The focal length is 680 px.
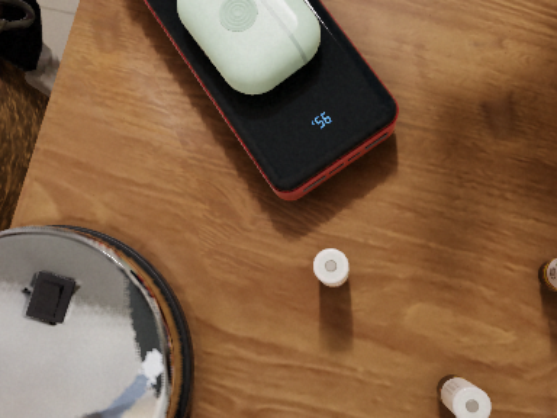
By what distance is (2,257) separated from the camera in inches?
12.06

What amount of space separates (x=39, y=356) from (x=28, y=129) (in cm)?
58.9

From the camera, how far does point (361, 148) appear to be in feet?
1.005

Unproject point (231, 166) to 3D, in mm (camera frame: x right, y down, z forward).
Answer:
(-23, -21, 334)

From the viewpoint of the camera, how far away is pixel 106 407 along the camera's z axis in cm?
29.2

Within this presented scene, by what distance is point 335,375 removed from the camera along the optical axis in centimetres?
31.5

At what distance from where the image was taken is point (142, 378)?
292 millimetres

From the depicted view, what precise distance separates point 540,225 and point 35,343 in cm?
23.5

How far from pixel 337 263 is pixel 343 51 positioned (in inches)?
3.77

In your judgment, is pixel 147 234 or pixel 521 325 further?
pixel 147 234

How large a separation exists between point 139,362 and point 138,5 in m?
0.184

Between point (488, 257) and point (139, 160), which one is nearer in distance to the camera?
point (488, 257)

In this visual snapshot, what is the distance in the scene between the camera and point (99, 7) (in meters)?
0.354

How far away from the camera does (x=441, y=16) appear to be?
13.15 inches

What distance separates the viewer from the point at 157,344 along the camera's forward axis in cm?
29.4

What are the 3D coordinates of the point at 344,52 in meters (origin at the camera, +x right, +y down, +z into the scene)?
(0.029, -0.069, 0.301)

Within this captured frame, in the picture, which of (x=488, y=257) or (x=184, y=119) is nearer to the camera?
(x=488, y=257)
